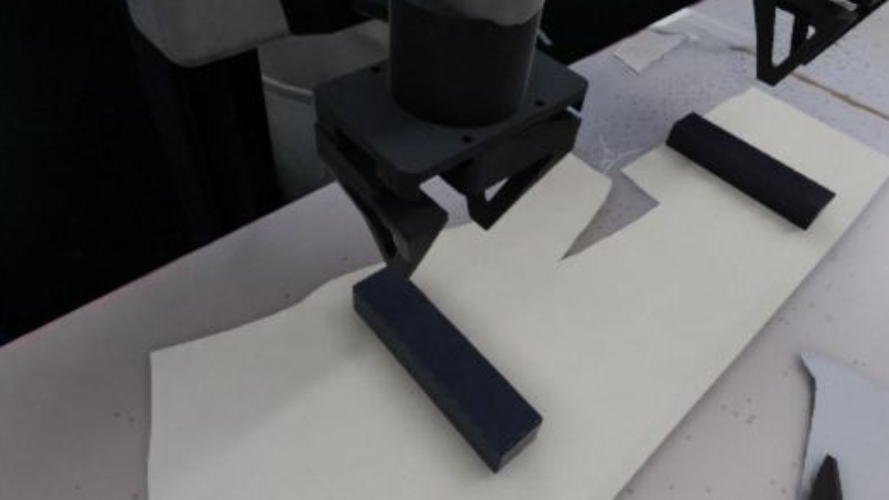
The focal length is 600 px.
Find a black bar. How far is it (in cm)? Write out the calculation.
Pixel: (487, 392)
Opposite edges: (371, 275), (522, 450)
Apparent size = √((522 − 371)² + (450 − 275)²) = 231 px
Physical size ≈ 14.4 cm
Distance from the camera = focal length × physical size ÷ apparent size = 600 × 14.4 ÷ 231 = 37.4 cm
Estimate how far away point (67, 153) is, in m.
1.61
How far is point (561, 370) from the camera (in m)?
0.39
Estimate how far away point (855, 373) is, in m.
0.41
